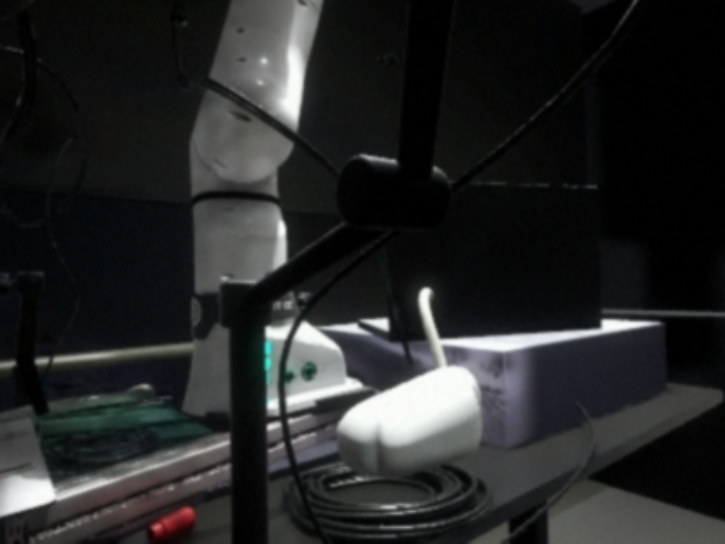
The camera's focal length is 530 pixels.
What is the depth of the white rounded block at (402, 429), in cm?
54.1
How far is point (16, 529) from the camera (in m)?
0.396
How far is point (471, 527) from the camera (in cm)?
45.9
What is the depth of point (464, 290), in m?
0.780
